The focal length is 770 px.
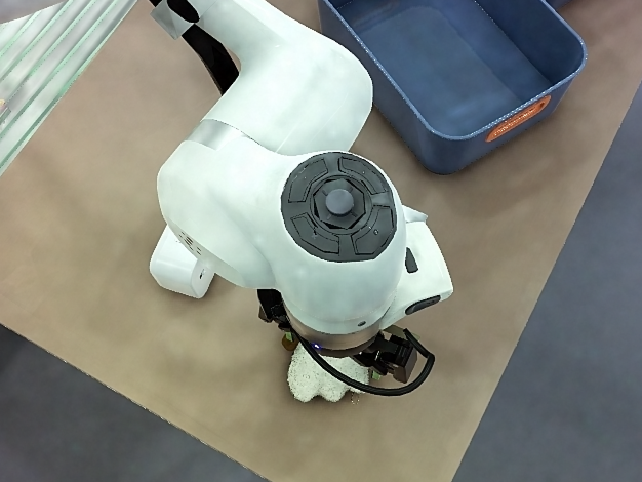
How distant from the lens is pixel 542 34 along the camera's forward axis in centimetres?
87.2

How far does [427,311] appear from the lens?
81.1cm

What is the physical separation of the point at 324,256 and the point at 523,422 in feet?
4.31

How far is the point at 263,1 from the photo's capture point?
52.8 cm

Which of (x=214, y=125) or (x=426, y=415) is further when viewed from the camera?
(x=426, y=415)

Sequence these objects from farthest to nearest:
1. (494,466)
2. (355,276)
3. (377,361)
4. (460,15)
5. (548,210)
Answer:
(494,466) > (460,15) > (548,210) > (377,361) > (355,276)

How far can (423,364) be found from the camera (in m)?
0.79

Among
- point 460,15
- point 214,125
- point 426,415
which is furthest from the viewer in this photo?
point 460,15

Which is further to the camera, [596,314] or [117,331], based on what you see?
[596,314]

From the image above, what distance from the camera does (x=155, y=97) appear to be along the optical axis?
92.1 cm

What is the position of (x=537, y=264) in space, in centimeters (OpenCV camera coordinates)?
(23.3, 2.5, 82.9)

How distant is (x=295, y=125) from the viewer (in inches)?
20.15

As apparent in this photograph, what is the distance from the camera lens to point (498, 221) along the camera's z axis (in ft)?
2.79

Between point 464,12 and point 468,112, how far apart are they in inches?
5.55

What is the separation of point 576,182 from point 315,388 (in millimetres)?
377

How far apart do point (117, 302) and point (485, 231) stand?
1.336 ft

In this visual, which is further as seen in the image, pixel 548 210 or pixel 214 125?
pixel 548 210

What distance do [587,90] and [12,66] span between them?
0.79m

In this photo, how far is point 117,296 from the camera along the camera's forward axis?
2.706ft

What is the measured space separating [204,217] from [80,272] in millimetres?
394

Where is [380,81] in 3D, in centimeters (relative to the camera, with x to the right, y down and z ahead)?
(6.5, -17.4, 84.1)

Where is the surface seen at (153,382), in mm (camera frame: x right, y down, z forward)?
(-173, 146, 788)

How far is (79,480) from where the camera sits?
160.3 cm
